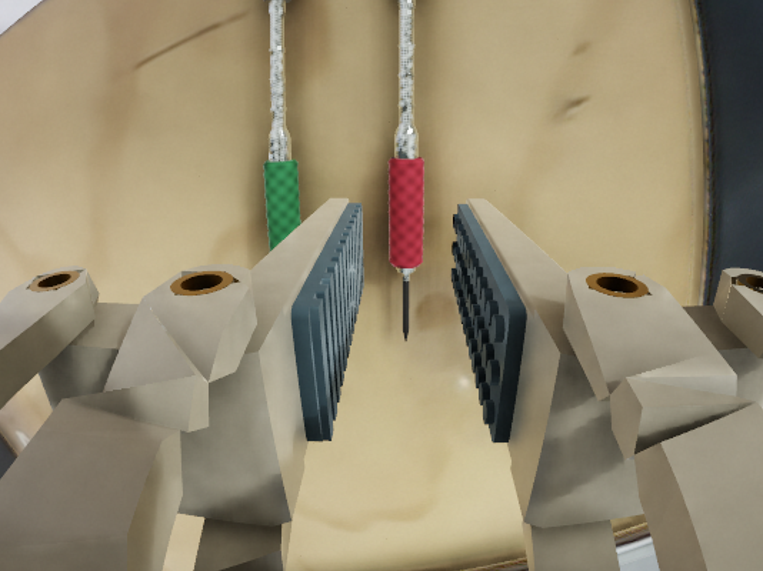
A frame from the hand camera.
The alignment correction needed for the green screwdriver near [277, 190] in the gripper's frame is 3 centimeters left and 1 centimeter up.
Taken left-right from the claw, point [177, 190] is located 7 centimeters left.
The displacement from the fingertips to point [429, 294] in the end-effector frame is 1 centimeter right, 3 centimeters down and 3 centimeters forward.
